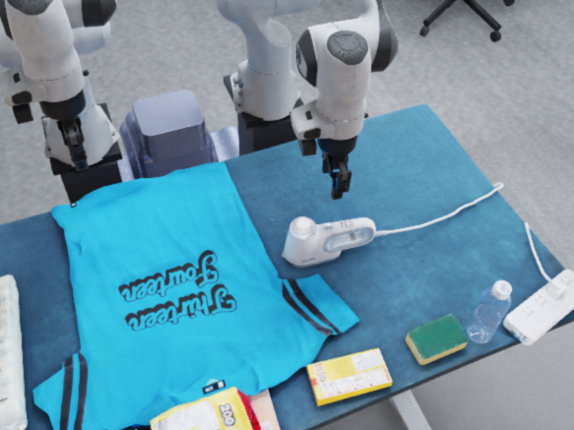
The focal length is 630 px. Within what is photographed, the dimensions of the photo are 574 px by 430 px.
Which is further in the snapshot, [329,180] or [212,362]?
[329,180]

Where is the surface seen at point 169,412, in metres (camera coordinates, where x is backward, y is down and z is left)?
(-1.095, 0.344, 0.203)

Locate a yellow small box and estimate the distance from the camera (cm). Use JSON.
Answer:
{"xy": [329, 376], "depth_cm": 120.4}

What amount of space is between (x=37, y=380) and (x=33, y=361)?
4.2cm

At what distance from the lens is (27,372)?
1.22 meters

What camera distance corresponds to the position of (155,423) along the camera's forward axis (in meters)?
1.09

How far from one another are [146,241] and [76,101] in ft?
1.42

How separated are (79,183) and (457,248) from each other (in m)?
0.93

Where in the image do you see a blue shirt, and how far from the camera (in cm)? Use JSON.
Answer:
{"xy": [163, 298], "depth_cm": 132.4}

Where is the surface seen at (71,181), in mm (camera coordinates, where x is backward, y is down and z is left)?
(-1565, -84, 538)

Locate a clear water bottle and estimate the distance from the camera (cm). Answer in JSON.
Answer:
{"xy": [482, 317], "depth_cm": 121.0}

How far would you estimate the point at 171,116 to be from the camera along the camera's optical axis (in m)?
1.66

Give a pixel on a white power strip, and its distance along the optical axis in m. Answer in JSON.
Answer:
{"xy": [537, 317], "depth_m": 1.293}

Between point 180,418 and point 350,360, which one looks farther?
point 350,360

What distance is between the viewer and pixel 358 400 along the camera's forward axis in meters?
1.20

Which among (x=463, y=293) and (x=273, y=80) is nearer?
(x=463, y=293)

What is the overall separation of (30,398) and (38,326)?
15.4 cm

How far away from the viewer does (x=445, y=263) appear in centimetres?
140.6

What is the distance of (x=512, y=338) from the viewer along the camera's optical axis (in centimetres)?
129.1

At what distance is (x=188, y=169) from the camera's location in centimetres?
155.6

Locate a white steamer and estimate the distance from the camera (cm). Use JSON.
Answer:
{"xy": [298, 245], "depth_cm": 133.7}

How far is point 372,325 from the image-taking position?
1302mm
